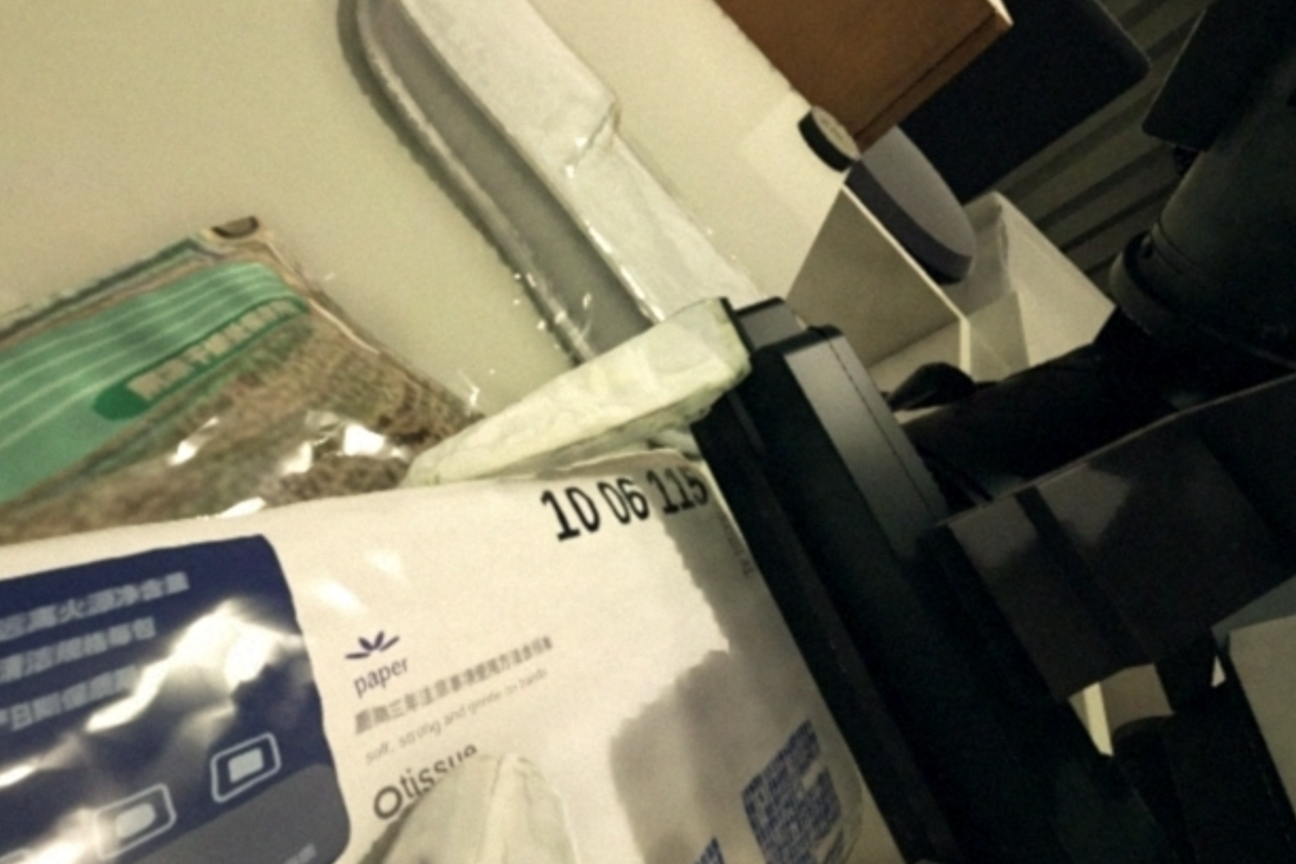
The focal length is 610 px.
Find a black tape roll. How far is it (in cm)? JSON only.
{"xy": [829, 142], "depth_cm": 51.6}
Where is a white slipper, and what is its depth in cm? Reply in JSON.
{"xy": [534, 113], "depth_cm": 22.3}
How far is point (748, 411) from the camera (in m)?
0.132
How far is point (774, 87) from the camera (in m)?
0.557
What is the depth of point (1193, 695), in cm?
41.1
